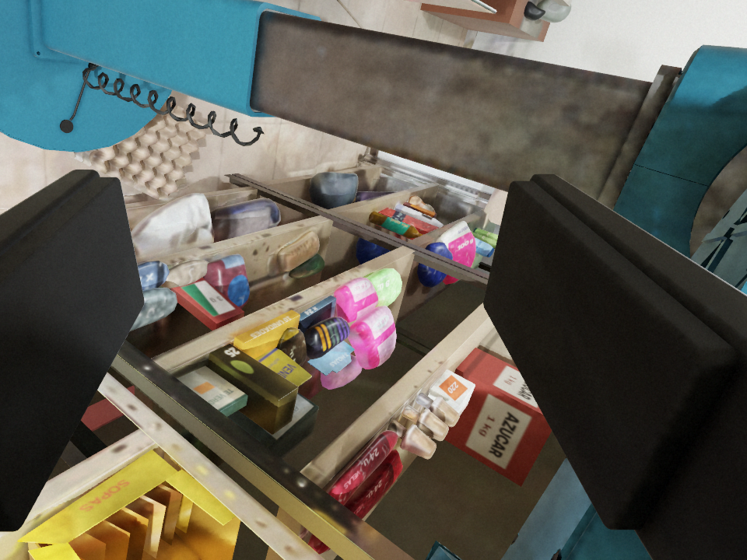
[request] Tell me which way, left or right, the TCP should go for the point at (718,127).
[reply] Confirmed: right.
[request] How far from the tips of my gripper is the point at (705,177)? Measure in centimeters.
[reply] It measures 40.1 cm.
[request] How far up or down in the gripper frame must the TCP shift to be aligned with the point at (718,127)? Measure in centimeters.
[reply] It's 4.5 cm down in the gripper's frame.
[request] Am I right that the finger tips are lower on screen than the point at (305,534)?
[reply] No.
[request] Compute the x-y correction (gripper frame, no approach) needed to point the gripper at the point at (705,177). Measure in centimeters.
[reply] It's 28.6 cm to the right and 7.9 cm down in the gripper's frame.
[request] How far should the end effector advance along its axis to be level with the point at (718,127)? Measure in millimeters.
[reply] Estimated 279 mm.
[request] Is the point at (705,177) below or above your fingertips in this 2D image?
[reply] In the 2D image, the point at (705,177) is above the fingertips.
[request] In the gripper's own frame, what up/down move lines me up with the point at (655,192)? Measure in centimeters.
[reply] The gripper should go 9.8 cm down.
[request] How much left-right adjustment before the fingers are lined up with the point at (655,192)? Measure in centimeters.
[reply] My estimate is 26.8 cm to the right.
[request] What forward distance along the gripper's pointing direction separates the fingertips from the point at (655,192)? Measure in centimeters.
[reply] I'd say 28.9 cm.
